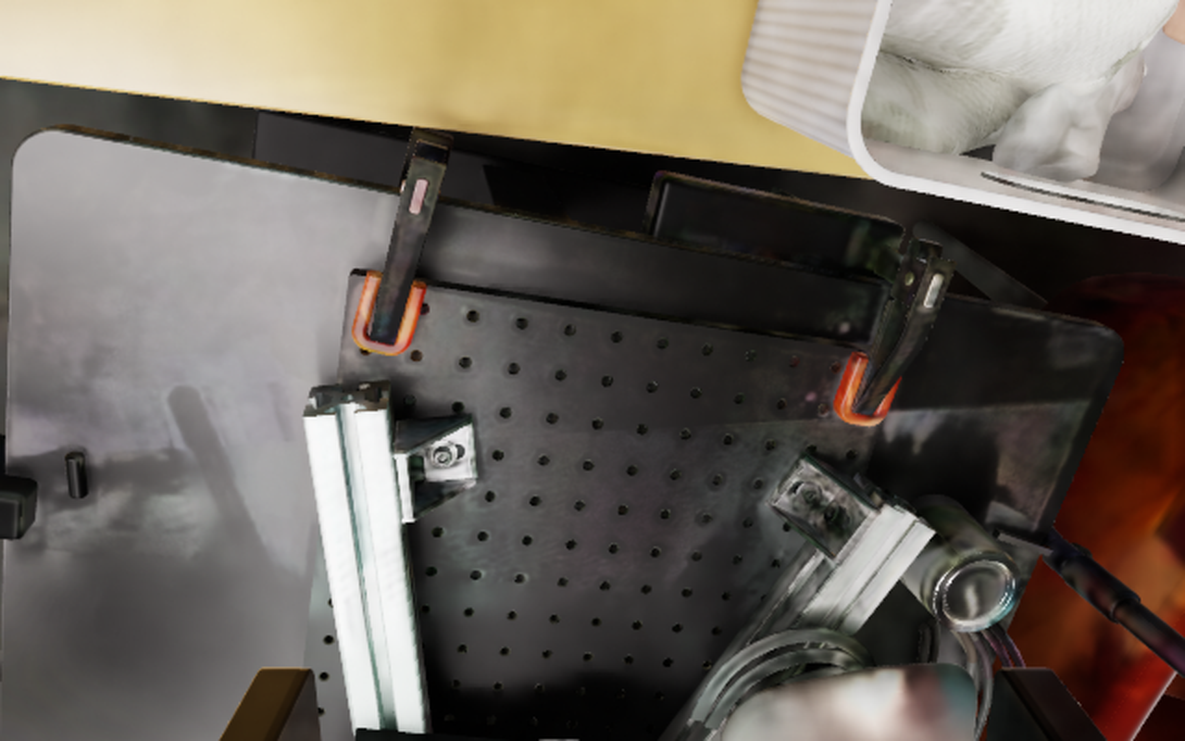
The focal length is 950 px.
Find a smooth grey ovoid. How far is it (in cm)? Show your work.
Location: (869, 703)
Endpoints: (709, 683), (975, 683)
Span in the image = 975 - 709 = 266 px
Actual span: about 14.9 cm
Depth = focal length * actual span / span in the image = 950 * 14.9 / 266 = 53.2 cm
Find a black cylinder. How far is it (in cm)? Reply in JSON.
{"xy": [73, 477], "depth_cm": 48.4}
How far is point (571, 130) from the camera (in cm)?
48.5
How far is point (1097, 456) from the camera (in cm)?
82.0
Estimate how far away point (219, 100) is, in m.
0.453
